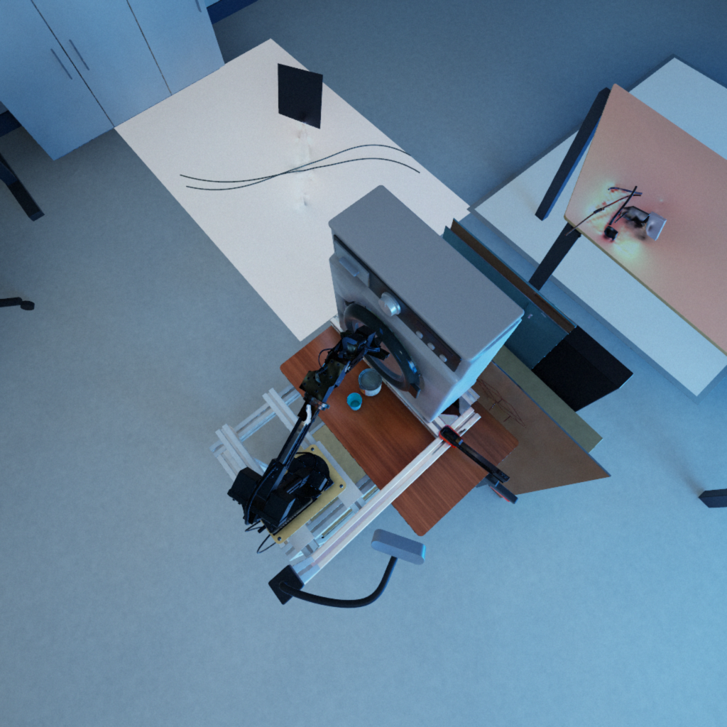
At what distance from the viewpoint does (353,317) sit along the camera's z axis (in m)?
0.957

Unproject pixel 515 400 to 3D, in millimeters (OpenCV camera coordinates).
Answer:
(391, 94, 1091)

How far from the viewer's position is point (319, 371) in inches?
27.51

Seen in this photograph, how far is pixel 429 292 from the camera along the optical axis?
30.00 inches

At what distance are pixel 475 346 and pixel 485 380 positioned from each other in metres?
0.468

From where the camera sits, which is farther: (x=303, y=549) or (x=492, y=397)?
(x=492, y=397)

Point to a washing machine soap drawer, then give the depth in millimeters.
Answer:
[352, 265], 845 millimeters

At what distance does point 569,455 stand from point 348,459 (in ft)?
2.974

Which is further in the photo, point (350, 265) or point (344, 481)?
point (344, 481)

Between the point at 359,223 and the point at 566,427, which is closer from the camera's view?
the point at 359,223

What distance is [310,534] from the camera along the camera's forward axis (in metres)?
1.037

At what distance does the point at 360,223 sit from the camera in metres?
0.817

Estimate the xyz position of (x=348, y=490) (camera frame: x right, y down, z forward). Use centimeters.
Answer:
(-3.9, 32.2, 107.1)

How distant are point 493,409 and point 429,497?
330 mm

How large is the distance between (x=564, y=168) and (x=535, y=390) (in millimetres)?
1231

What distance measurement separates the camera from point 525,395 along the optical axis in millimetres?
1034

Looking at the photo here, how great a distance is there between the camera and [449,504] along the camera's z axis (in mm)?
1095

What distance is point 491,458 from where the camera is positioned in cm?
113.3
